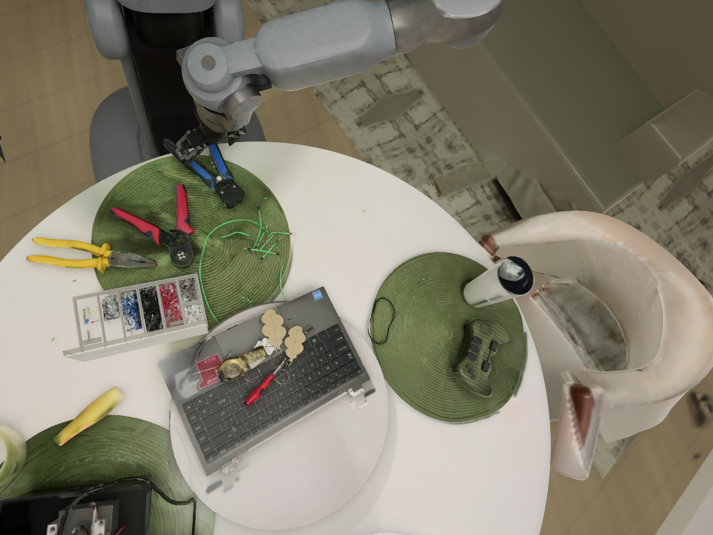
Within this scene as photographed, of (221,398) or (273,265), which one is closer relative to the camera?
(221,398)

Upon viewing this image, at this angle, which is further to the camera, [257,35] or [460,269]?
[460,269]

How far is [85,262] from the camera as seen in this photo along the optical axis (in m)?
0.835

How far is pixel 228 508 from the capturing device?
779 mm

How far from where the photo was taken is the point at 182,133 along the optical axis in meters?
1.248

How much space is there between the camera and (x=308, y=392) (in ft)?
2.805

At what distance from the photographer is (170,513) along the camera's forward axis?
2.545ft

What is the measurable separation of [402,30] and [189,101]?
67.7 cm

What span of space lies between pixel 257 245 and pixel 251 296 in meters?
0.110

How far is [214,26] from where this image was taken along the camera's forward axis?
887 millimetres

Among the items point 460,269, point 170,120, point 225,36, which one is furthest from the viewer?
point 170,120

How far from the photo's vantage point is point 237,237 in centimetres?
94.9

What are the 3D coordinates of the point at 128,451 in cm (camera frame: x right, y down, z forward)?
(-39.4, 31.7, 78.6)

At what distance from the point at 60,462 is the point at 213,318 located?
33.6 cm

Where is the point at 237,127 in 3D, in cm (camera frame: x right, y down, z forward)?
(-18.2, -21.2, 69.1)

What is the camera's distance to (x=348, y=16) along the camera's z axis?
58.4 cm

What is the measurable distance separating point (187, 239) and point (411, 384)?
54.7cm
